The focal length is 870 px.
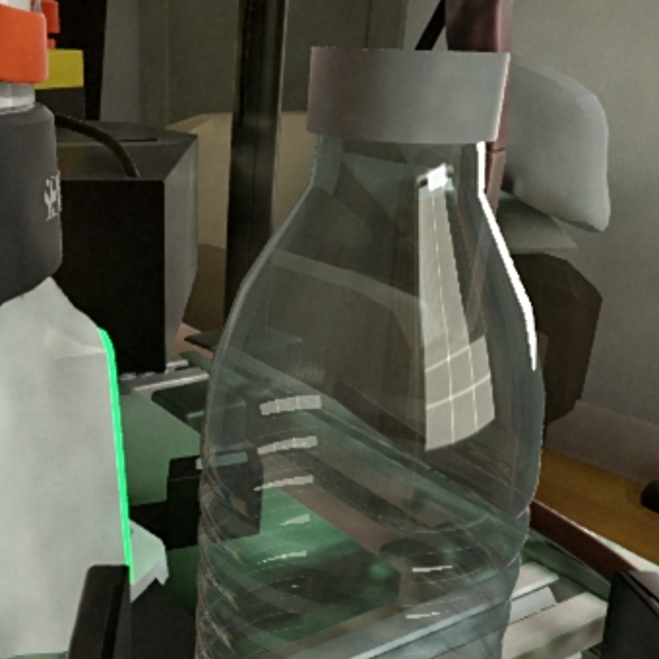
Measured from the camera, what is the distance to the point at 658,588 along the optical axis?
15.0 cm

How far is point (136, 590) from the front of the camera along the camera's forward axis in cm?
24.3

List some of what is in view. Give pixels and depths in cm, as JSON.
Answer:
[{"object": "clear plastic bottle", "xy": [303, 627], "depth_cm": 13.9}]

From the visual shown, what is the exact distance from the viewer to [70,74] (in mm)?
577

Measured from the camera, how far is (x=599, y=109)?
75.87 inches

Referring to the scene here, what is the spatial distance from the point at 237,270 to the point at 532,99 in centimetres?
148.0

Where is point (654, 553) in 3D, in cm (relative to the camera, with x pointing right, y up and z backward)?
(65.9, -46.8, -185.2)

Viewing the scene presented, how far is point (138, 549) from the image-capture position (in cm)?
26.0

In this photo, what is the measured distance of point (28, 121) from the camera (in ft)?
0.564

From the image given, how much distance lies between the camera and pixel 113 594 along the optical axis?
0.133 metres

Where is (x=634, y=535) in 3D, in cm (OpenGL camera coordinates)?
(64.1, -44.7, -191.6)

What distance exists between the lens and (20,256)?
171mm
